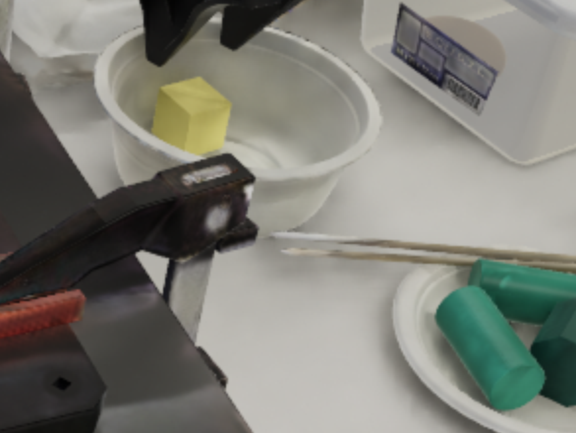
What's the range from the camera to the green block located at (569, 341)? [inches] Roughly is fine. Number only. 27
What's the camera's distance to the yellow block located at (183, 121)? [inches] Roughly is fine. Number only. 31
farther from camera: the spot at pixel (136, 388) than the green roller located at (490, 365)? no
